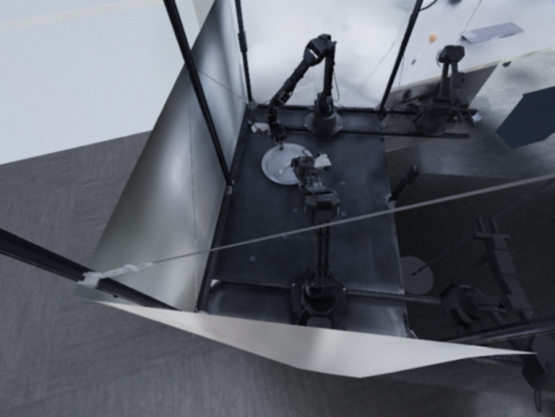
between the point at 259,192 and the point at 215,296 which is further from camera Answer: the point at 259,192
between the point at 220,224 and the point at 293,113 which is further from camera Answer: the point at 293,113
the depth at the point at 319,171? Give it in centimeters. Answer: 130 centimetres
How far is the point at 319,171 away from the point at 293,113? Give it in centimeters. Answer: 44 centimetres
